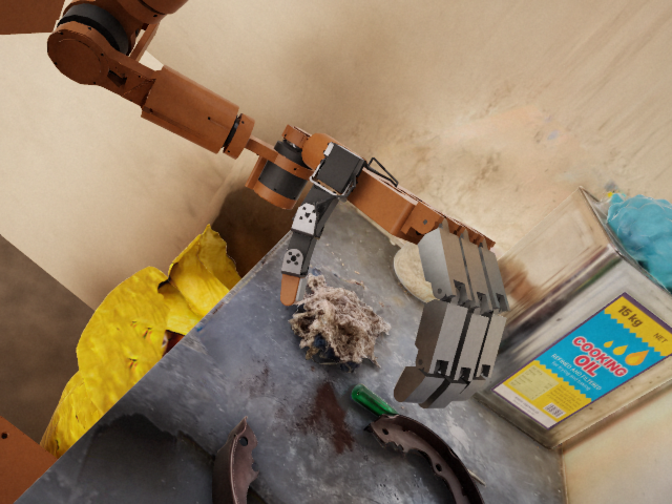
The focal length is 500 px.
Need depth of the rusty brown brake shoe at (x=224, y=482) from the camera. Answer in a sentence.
Relative to the camera, the rusty brown brake shoe at (x=224, y=482) sits at a depth of 18.3 inches.
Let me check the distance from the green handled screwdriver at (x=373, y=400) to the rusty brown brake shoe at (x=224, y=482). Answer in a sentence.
The distance of the green handled screwdriver at (x=373, y=400) from the rusty brown brake shoe at (x=224, y=482) is about 10.0 inches.
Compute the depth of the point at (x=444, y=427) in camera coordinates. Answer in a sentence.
The point at (x=444, y=427) sits 29.6 inches from the camera.
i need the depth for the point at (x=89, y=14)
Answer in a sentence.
The camera sees the point at (x=89, y=14) at a depth of 23.5 inches.
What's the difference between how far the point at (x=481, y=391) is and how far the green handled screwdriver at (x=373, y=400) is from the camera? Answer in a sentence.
Depth-wise, the point at (x=481, y=391) exceeds the green handled screwdriver at (x=373, y=400) by 6.7 inches.
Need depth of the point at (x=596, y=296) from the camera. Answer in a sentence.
The estimated depth of the point at (x=596, y=296) from the camera is 28.0 inches.
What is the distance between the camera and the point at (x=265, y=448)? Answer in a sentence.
The point at (x=265, y=448) lies at roughly 21.5 inches from the camera.
